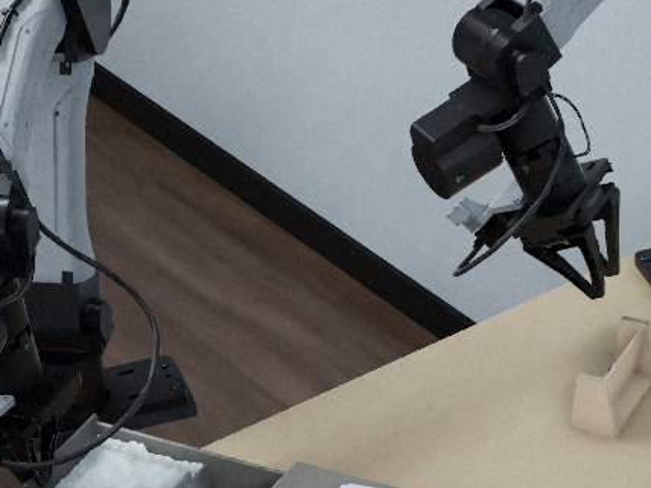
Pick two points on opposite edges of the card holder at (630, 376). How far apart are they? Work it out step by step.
True size ≈ 11.8 cm
Edge pixels: (580, 431), (650, 329)
Size in pixels = √((650 − 580)² + (431 − 329)²) = 124 px
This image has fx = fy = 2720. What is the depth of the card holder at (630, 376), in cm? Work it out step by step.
Depth = focal length × true size / size in pixels = 2720 × 11.8 / 124 = 258.8 cm
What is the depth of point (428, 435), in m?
2.425
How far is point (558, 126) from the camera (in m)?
2.341
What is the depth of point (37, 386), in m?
2.236
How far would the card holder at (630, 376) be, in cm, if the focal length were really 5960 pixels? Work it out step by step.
Depth = focal length × true size / size in pixels = 5960 × 11.8 / 124 = 567.2 cm
